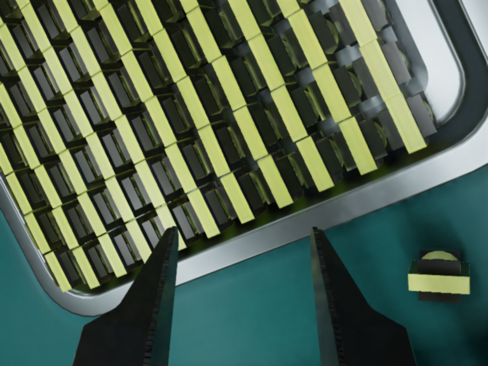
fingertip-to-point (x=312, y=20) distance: 0.13 metres
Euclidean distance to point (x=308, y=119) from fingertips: 0.11 metres
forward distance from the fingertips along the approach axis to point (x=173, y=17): 0.15 metres
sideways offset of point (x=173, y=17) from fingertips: left by 0.03 metres
